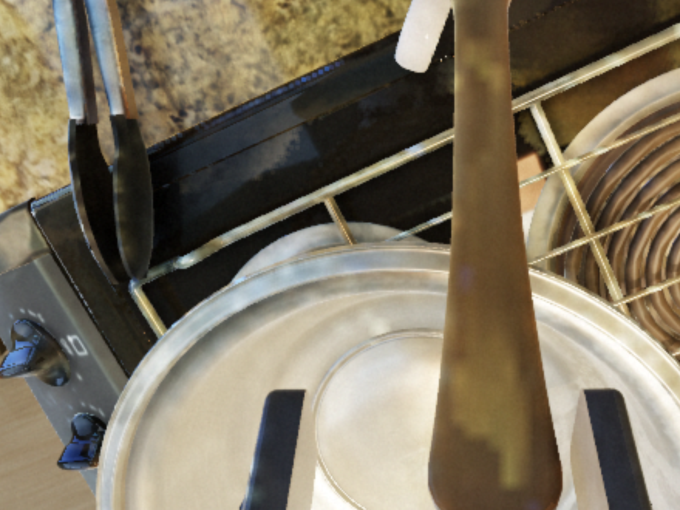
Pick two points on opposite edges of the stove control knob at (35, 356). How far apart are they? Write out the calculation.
Actual span ≈ 3.2 cm
Edges: (33, 375), (40, 326)
Apparent span = √((40 − 33)² + (375 − 326)²) = 49 px
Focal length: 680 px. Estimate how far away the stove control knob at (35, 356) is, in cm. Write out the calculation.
Distance = focal length × actual span / apparent span = 680 × 3.2 / 49 = 44.4 cm
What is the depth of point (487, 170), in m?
0.178
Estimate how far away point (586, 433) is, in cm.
11.5
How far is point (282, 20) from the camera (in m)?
0.390
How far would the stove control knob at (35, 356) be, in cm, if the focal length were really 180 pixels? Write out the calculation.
Distance = focal length × actual span / apparent span = 180 × 3.2 / 49 = 11.8 cm
